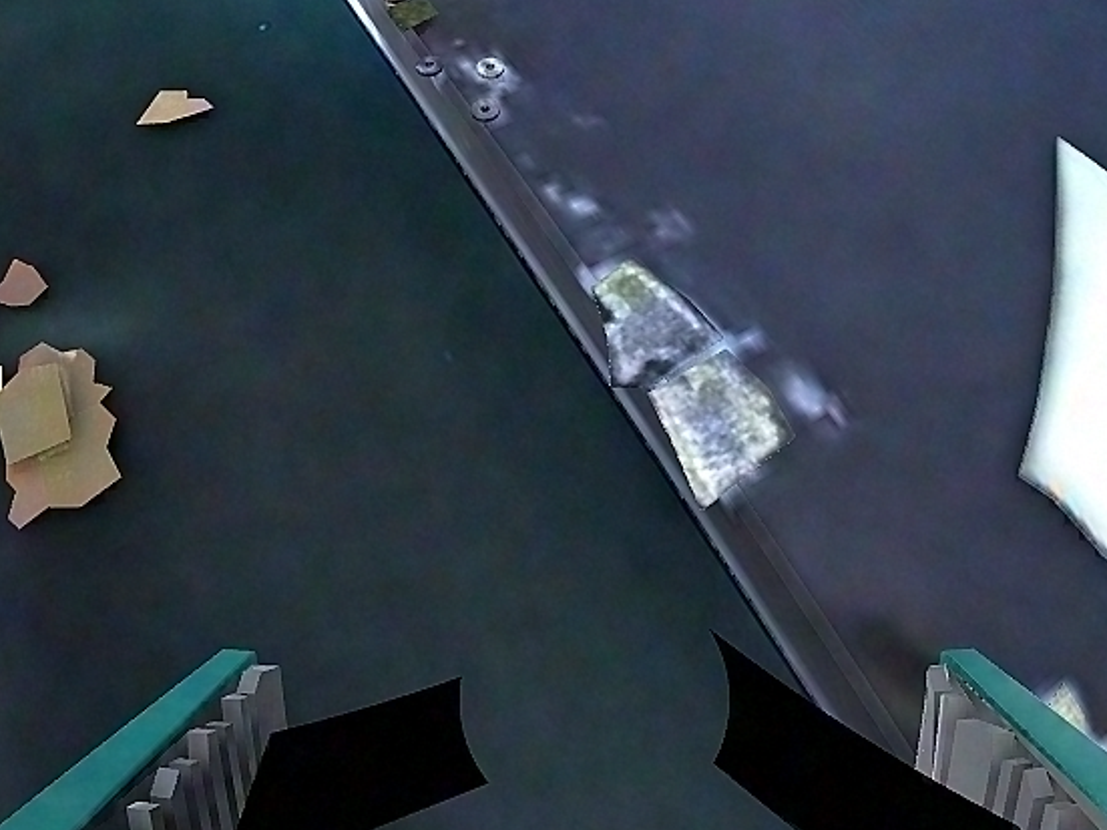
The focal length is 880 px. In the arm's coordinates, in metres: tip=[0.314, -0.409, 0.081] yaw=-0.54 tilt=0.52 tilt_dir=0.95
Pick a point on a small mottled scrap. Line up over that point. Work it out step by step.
Small mottled scrap: at (631, 290)
Going straight down, the gripper lands at: (581, 773)
Offset right in the image ≈ 0.008 m
Offset up in the image ≈ 0.080 m
Image right, in the arm's axes = (cos(yaw), sin(yaw)) = (cos(-0.54), sin(-0.54)) = (0.858, -0.514)
Image up, in the arm's axes = (-sin(yaw), cos(yaw)) = (0.514, 0.858)
Move = offset right × image right + offset up × image up = 0.008 × (0.858, -0.514) + 0.080 × (0.514, 0.858) = (0.048, 0.065) m
New position = tip + move = (0.314, -0.409) + (0.048, 0.065) = (0.362, -0.344) m
Length of the move = √(0.048² + 0.065²) = 0.081 m
Lined up to begin with (within 0.02 m)? 0.081 ≥ 0.02, so no
